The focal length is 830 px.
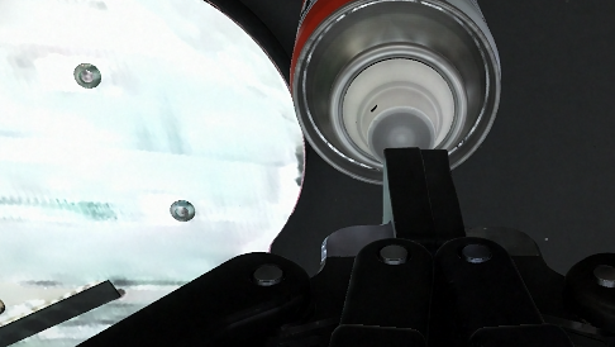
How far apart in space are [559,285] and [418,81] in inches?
2.77

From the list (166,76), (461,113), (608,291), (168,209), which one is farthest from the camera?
(168,209)

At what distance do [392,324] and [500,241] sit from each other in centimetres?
3.5

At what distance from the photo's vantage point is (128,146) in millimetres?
345

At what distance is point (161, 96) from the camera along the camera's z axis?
334mm

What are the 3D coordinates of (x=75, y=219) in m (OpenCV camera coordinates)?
(-0.099, 0.020, 0.363)

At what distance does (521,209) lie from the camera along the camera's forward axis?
1.230 ft

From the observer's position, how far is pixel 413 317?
0.363 ft

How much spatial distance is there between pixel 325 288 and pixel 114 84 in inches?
8.93

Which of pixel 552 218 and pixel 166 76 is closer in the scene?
pixel 166 76

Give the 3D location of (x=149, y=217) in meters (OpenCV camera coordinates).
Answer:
(-0.067, 0.019, 0.361)

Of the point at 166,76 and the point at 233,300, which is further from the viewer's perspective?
the point at 166,76

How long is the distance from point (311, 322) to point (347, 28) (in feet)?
0.303

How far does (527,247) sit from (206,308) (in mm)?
54

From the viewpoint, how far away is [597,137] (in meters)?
0.356

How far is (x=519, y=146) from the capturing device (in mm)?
360

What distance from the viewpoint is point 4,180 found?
35.6 centimetres

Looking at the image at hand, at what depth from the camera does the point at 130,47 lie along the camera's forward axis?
32.5 centimetres

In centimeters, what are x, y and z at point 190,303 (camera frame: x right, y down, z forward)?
(-1.6, 1.8, 11.5)

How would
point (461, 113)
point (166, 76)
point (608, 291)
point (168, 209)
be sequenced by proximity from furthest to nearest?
point (168, 209) > point (166, 76) > point (461, 113) > point (608, 291)

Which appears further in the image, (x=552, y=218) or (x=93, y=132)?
(x=552, y=218)

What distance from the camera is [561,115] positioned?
1.156 ft

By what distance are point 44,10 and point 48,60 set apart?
20 mm
